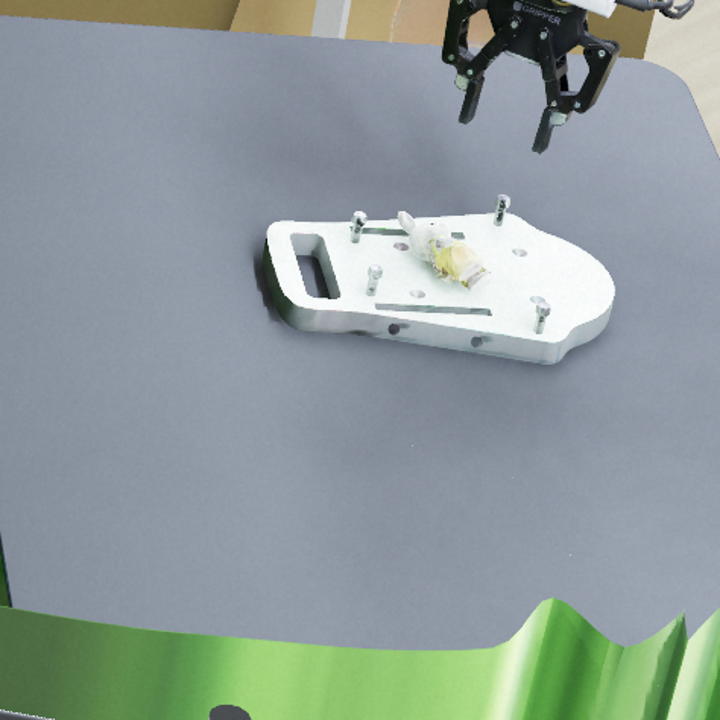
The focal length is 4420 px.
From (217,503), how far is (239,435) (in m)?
0.095

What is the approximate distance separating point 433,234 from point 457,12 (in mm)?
178

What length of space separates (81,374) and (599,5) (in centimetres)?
48.9

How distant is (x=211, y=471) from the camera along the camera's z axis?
3.289 metres

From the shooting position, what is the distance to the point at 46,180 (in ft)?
11.797

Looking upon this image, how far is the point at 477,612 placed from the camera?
3.197 metres

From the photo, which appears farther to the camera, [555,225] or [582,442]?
[555,225]

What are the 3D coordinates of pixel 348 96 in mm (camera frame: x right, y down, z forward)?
(-10, -226, 3796)

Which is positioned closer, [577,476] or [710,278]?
[577,476]

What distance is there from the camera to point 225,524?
3.235 m

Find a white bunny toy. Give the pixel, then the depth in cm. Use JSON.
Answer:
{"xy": [436, 242], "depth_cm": 351.4}

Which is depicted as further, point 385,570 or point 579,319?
point 579,319

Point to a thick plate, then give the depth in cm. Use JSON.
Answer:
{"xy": [526, 290], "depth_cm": 353.8}

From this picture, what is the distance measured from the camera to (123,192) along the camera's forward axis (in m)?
3.601

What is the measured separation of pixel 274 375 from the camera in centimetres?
341.2

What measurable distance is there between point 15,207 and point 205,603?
1.731 feet

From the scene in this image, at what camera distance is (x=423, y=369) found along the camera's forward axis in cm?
345.6

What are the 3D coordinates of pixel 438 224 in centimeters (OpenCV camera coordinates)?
(6.3, -10.9, 353.9)

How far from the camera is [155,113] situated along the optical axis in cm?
371.6
